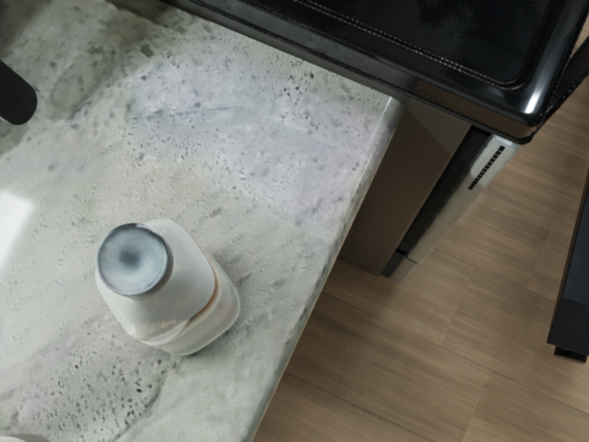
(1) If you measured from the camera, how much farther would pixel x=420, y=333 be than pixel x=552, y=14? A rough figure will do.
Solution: The range offset of pixel x=420, y=333 beyond pixel x=552, y=14 is 0.9 m.
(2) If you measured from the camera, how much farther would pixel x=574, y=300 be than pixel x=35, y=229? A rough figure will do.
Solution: The range offset of pixel x=574, y=300 beyond pixel x=35, y=229 is 0.7 m.
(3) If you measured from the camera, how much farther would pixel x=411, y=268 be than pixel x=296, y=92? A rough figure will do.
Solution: The range offset of pixel x=411, y=268 beyond pixel x=296, y=92 is 0.6 m.
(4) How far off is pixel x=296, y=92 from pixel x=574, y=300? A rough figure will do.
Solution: Pixel x=574, y=300 and pixel x=296, y=92 are 0.8 m apart.
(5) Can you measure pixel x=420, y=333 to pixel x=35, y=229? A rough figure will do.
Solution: Pixel x=420, y=333 and pixel x=35, y=229 are 1.0 m apart.
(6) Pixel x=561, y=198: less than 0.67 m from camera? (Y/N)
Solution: N
